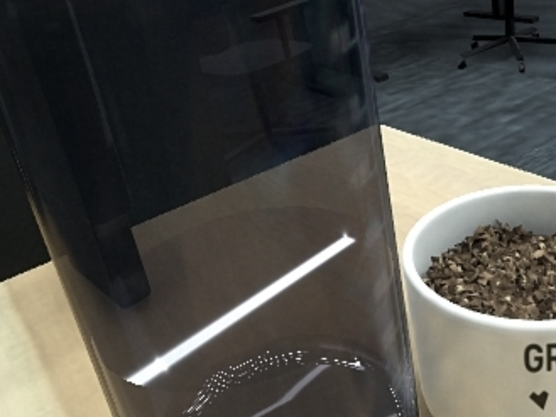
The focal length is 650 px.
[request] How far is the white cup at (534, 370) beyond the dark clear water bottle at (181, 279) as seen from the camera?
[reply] 2.9 cm
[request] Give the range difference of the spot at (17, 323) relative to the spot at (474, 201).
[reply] 9.9 cm
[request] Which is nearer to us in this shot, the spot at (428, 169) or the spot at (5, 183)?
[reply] the spot at (428, 169)
